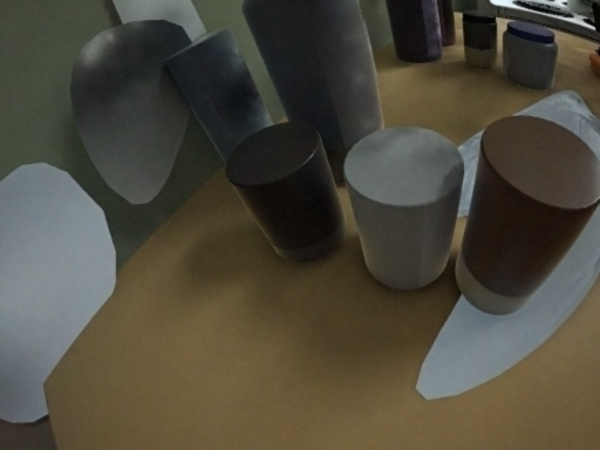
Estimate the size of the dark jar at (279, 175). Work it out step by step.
True size ~ 10.0 cm
Edges: (263, 127), (308, 261)
Apparent size = sqrt((308 - 263)**2 + (261 - 127)**2) = 141 px
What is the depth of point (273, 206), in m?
0.162
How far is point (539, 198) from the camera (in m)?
0.070
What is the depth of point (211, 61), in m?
0.204
